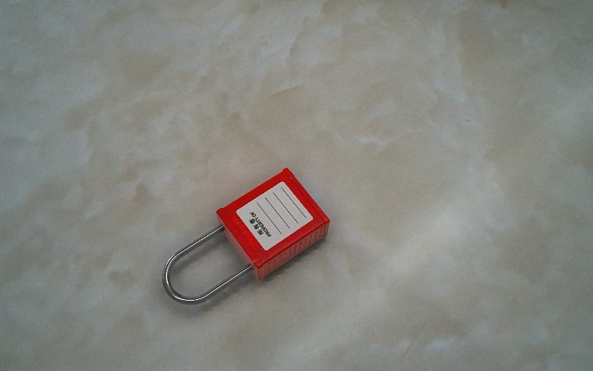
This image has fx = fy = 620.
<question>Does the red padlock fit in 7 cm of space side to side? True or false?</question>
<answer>true</answer>
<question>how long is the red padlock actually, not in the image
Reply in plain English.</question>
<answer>It's about 8.7 cm long.</answer>
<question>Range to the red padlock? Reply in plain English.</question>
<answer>Approximately 31.4 cm.</answer>
